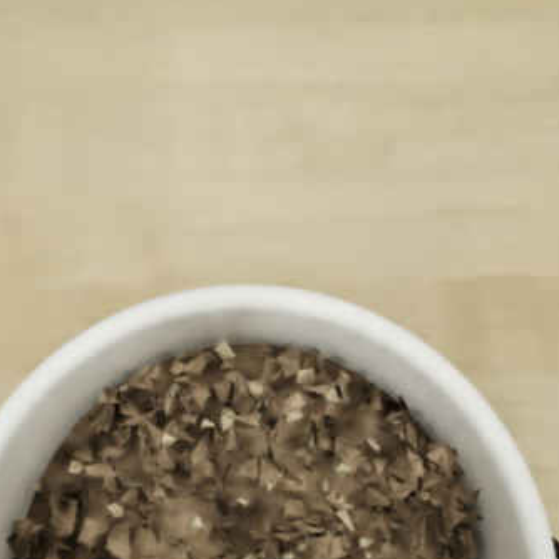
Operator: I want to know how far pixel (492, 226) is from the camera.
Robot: roughly 18.1cm
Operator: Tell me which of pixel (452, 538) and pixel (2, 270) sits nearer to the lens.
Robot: pixel (452, 538)
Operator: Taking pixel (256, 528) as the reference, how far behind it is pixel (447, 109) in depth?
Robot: roughly 10.1cm
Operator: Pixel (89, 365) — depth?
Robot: roughly 8.9cm
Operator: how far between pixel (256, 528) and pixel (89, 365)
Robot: roughly 3.4cm
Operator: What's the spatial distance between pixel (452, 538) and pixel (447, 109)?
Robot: roughly 13.2cm
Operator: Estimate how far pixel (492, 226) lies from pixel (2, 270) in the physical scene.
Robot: roughly 13.2cm
